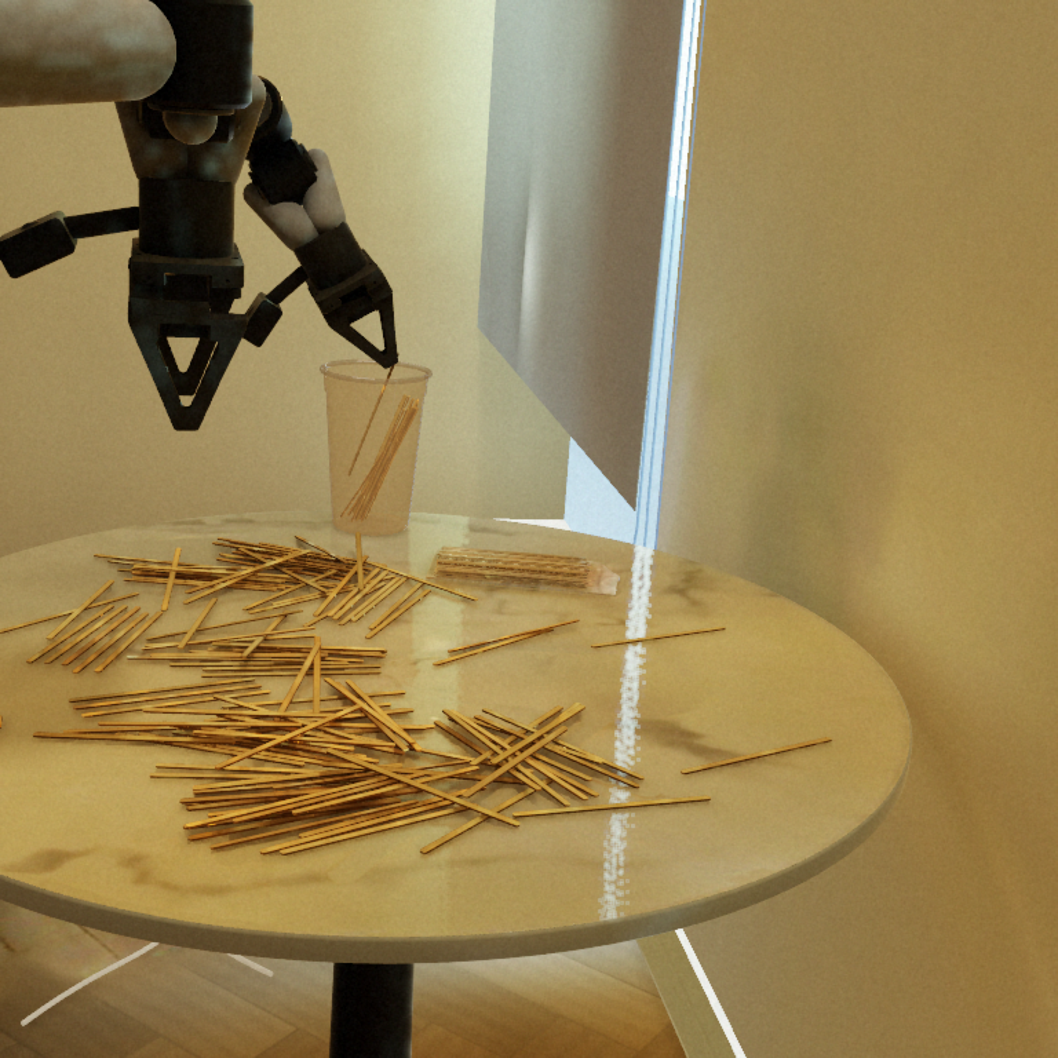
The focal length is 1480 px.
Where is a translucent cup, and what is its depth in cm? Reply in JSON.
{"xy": [374, 407], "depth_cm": 140.6}
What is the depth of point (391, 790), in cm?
91.2
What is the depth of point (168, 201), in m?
0.873
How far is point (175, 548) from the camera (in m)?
1.331
